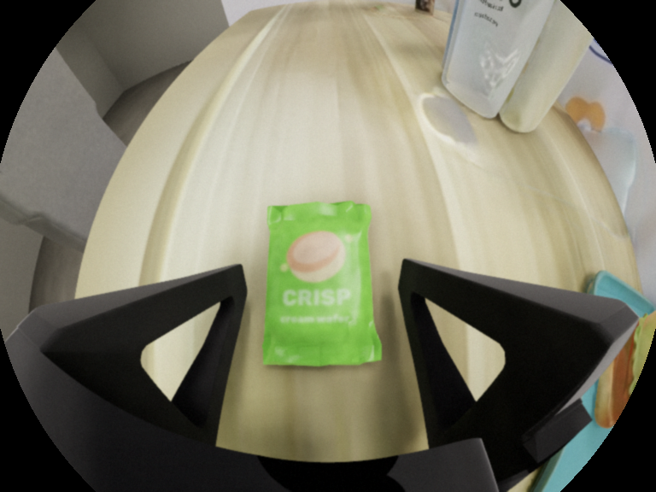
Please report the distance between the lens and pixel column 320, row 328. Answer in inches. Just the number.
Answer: 3.4
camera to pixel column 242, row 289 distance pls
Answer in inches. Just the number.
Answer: 3.5
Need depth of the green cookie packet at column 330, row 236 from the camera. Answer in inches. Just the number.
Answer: 3.9
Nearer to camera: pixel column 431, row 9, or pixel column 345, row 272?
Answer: pixel column 345, row 272
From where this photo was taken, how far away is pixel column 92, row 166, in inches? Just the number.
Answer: 7.4
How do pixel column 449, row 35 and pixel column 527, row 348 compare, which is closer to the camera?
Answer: pixel column 527, row 348
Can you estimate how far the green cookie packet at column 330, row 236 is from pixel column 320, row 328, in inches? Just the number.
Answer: 1.5
